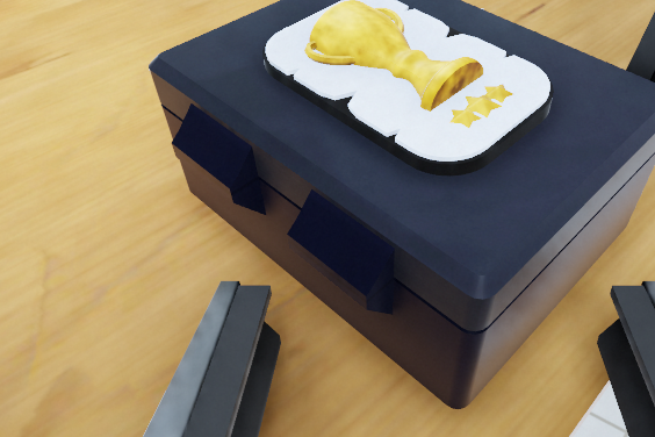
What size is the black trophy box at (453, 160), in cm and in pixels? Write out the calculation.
Real size ≈ 12.3 cm
Edges: (268, 5), (587, 271)
Size in pixels = √((587 - 268)² + (271 - 5)²) = 415 px
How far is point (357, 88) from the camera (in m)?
0.14
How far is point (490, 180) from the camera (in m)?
0.13
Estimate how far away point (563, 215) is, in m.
0.12
